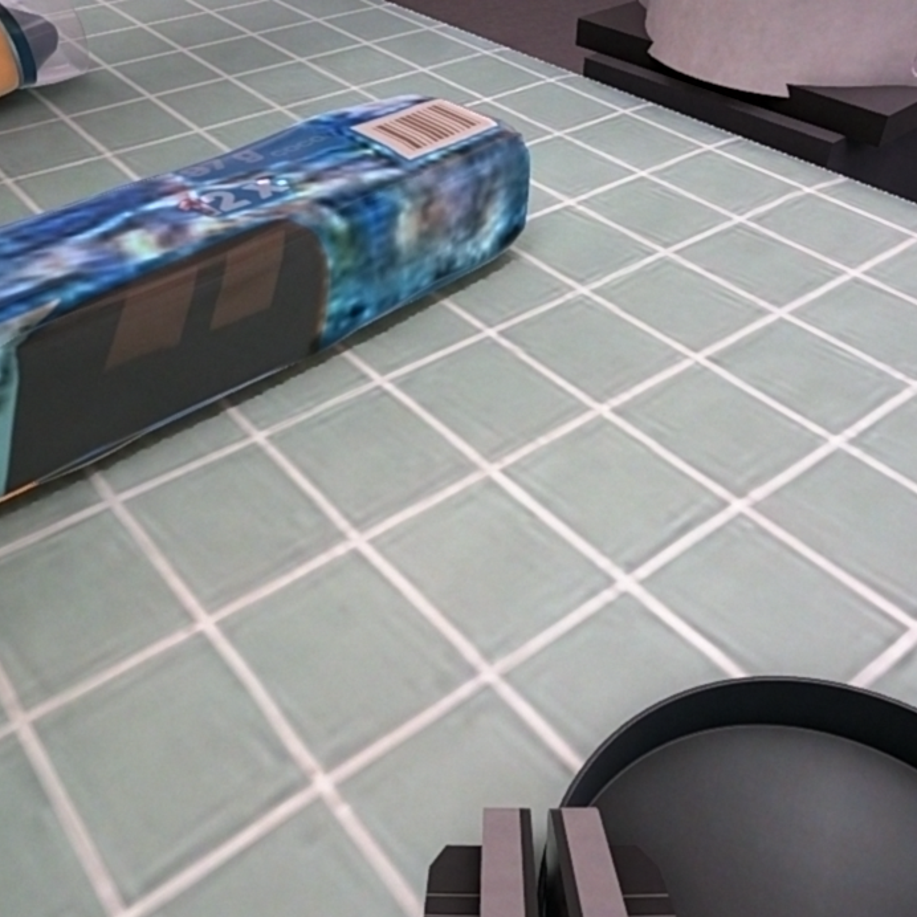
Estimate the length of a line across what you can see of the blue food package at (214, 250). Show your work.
True size ≈ 6.2 cm
Opposite edges: (180, 168), (267, 374)
Size in pixels = √((267 - 180)² + (374 - 168)²) = 224 px
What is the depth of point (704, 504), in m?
0.22
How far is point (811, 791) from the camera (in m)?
0.15
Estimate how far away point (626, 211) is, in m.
0.33
